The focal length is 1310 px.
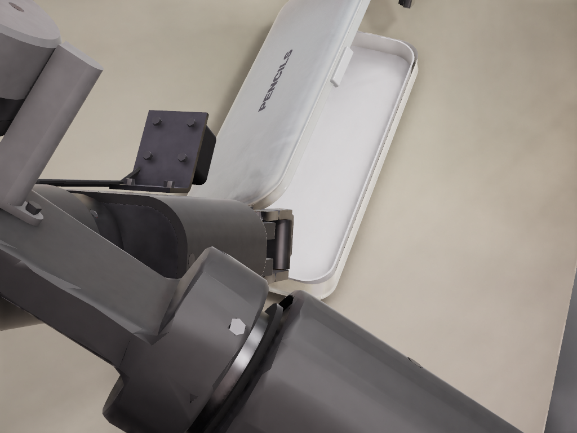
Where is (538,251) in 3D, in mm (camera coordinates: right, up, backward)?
(139, -19, -728)

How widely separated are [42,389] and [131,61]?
9.48 inches

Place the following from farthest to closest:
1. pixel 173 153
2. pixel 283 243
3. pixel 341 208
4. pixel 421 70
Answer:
pixel 421 70, pixel 341 208, pixel 283 243, pixel 173 153

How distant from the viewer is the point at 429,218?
0.743 meters

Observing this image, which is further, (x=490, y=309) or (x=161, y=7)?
(x=161, y=7)

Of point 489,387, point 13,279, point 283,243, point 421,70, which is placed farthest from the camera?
point 421,70

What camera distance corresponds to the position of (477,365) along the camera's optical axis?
26.83 inches

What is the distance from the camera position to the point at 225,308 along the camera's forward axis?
320 millimetres

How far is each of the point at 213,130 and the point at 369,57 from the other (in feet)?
0.369

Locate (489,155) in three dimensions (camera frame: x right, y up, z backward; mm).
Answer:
(119, 36, -773)

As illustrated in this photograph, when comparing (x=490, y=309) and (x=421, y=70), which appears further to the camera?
(x=421, y=70)

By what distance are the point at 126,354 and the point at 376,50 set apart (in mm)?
532

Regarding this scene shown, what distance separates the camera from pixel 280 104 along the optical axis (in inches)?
27.57

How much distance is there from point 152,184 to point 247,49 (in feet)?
1.016

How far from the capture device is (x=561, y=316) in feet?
2.299

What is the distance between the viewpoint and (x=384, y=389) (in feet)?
1.058

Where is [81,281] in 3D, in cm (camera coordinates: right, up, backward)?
(-5.0, -1.6, -31.9)

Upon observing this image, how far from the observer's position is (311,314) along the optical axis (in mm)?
327

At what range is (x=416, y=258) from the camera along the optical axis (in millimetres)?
725

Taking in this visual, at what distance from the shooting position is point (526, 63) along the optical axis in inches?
32.30

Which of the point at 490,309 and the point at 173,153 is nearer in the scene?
the point at 173,153

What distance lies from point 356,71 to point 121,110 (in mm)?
147

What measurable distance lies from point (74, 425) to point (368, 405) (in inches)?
14.53
